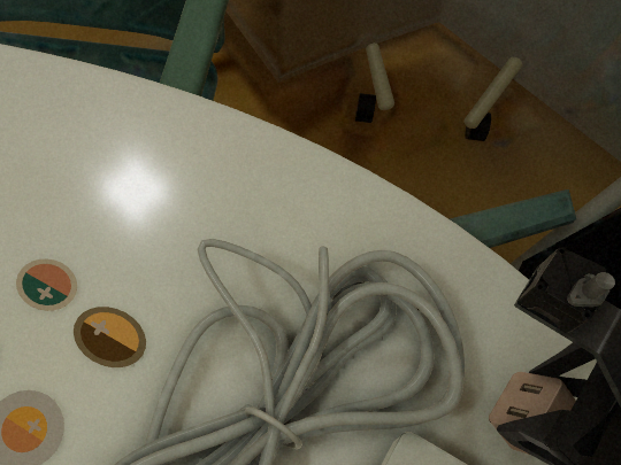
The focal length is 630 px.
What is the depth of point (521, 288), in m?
0.459
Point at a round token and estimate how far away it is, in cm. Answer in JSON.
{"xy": [107, 343], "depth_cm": 45.7}
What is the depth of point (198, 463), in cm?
40.5
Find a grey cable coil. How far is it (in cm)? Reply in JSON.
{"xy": [319, 326], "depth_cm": 39.5}
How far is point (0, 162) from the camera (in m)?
0.531
